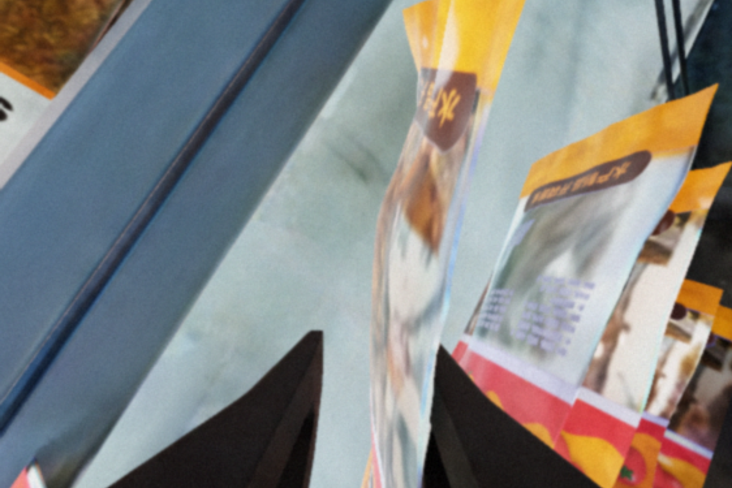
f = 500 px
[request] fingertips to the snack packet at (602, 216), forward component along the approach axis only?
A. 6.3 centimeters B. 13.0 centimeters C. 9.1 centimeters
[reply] A
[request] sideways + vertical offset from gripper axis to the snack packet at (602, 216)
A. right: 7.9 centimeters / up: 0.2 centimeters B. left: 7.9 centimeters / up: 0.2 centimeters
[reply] A
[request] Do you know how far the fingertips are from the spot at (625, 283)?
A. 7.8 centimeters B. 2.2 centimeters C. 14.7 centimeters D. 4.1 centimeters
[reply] A
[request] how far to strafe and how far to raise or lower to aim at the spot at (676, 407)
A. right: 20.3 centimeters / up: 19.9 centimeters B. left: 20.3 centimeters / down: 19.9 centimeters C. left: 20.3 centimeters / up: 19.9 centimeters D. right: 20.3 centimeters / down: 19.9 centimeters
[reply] D
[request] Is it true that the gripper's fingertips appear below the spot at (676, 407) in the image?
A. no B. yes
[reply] A
